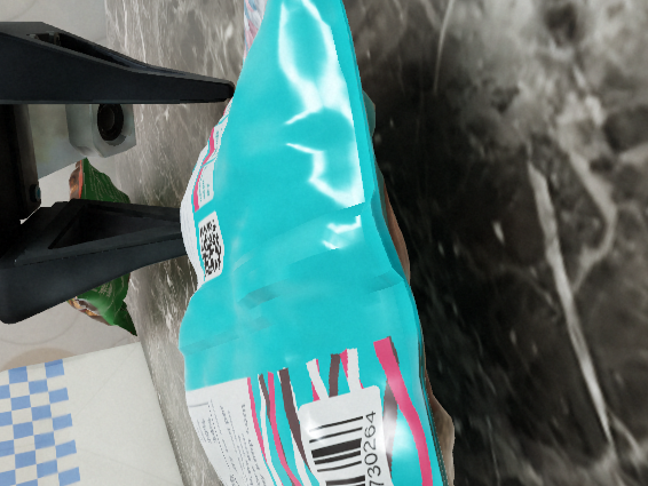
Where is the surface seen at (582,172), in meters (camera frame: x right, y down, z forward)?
(0.039, -0.011, 0.099)

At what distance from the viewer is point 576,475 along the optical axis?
107 mm

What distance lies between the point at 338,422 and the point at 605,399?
0.041 metres

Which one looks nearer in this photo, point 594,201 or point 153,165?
point 594,201

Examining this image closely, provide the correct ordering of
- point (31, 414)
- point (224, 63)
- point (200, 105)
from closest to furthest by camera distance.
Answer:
point (224, 63), point (200, 105), point (31, 414)

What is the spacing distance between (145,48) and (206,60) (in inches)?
5.36

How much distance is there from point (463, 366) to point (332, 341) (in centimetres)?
4.2

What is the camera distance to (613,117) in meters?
0.093

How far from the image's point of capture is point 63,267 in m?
0.209

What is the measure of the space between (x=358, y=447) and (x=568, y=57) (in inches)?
2.58

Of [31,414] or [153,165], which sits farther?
[31,414]

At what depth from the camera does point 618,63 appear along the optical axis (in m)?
0.091

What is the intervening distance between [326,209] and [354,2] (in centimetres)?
7.7

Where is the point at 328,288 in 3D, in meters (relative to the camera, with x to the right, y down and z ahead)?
(0.001, 0.007, 0.099)

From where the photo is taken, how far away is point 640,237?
3.58 inches

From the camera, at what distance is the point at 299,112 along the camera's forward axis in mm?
104

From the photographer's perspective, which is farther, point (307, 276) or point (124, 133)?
point (124, 133)

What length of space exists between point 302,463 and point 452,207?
0.057 meters

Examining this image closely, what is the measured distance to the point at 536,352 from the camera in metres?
0.112

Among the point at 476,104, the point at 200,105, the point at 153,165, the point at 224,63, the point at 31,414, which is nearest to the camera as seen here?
the point at 476,104

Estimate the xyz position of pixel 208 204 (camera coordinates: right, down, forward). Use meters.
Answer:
(-0.024, -0.008, 0.138)

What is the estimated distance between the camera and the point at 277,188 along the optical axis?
0.351 feet

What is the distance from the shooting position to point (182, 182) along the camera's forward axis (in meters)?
0.346
